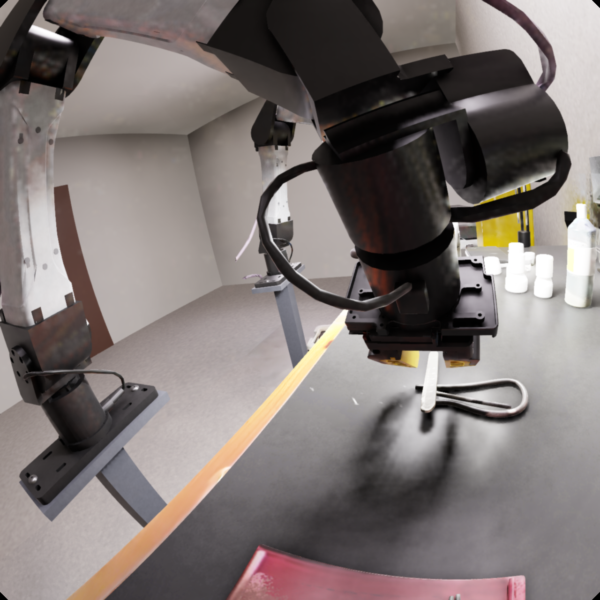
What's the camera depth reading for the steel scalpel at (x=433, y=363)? I'd say 261 millimeters.
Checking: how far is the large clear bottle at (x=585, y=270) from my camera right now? It's roughly 250 millimeters from the lens.
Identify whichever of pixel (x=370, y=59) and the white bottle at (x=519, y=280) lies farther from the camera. That would be the white bottle at (x=519, y=280).
